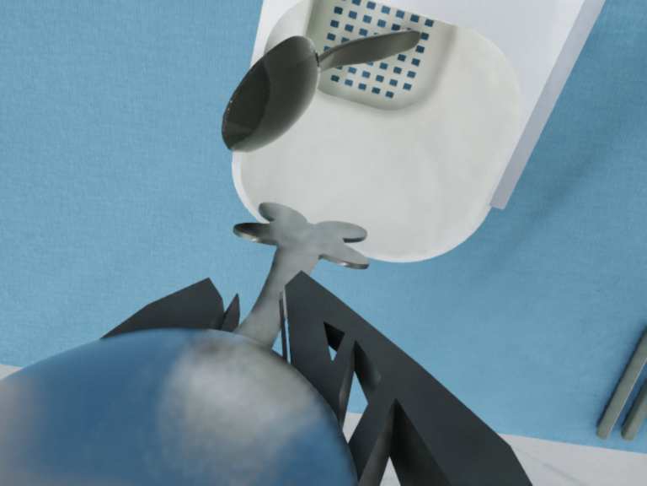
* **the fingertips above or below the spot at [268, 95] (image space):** below
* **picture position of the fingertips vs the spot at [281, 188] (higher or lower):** lower
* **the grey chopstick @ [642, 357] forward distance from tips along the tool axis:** 6.7 in
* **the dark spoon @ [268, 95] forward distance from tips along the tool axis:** 3.4 in
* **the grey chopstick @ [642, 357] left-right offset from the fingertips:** 7.6 in right
